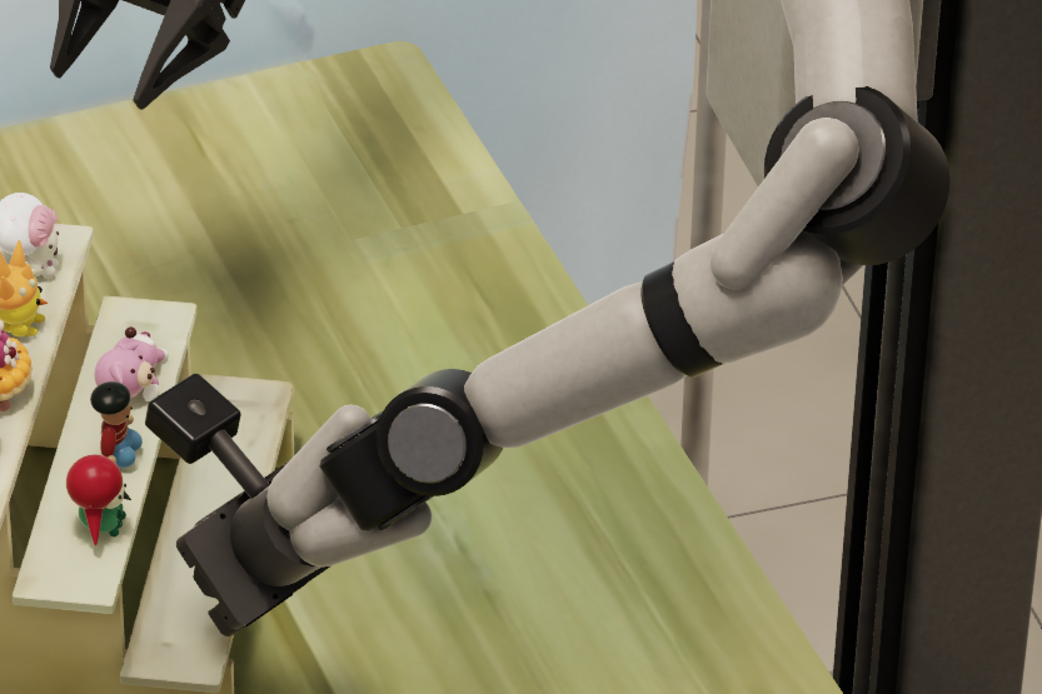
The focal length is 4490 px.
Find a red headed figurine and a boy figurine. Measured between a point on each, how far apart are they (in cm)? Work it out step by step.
Red headed figurine: at (98, 489), depth ≈ 273.5 cm
Boy figurine: at (116, 395), depth ≈ 279.0 cm
Gap in the image plane ≈ 5.5 cm
Depth gap = 279.0 - 273.5 = 5.5 cm
Straight-line distance = sqrt(gap in the image plane^2 + depth gap^2) = sqrt(5.5^2 + 5.5^2) = 7.8 cm
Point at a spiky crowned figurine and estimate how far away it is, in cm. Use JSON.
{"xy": [15, 303], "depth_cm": 280.6}
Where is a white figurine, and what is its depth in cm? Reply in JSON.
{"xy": [8, 219], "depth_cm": 285.1}
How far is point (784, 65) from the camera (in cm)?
286.3
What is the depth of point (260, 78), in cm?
333.6
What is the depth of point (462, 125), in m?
3.288
